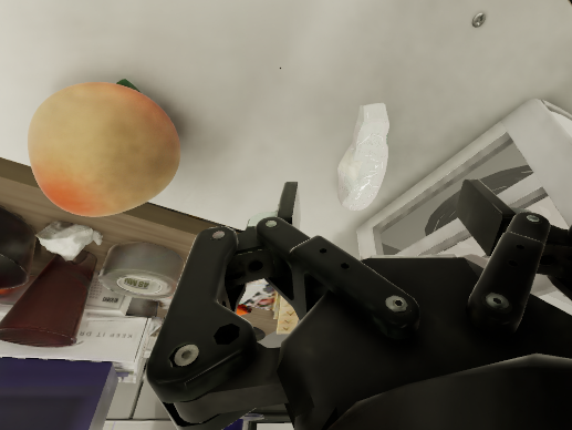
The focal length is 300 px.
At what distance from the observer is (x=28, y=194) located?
1.393 ft

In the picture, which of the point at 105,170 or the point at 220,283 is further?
the point at 105,170

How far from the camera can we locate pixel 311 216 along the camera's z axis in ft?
1.001

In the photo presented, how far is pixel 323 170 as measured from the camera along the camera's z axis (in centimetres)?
25.3

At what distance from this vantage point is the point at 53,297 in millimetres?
466

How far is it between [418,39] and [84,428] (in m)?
0.626

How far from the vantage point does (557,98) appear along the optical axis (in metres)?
0.183

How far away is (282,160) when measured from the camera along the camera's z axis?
247mm

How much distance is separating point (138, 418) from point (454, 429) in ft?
3.457

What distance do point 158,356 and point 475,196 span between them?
0.138m

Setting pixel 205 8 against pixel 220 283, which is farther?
pixel 205 8

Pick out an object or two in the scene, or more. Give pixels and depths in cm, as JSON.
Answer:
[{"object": "purple box", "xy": [70, 409], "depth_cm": 48.2}, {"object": "grey duct tape roll", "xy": [160, 280], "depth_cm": 50.6}, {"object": "dark red cup", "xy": [50, 305], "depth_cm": 45.8}, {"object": "peach", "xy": [95, 162], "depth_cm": 16.9}]

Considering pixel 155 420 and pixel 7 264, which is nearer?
pixel 7 264

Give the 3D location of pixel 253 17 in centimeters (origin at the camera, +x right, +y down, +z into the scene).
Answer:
(-1.5, -10.7, 16.7)

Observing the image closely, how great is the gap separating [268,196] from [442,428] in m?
0.256

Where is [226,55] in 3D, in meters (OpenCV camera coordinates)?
(-0.033, -0.095, 0.185)

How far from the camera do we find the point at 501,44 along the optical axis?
0.531 feet

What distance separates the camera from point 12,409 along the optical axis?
0.467 meters
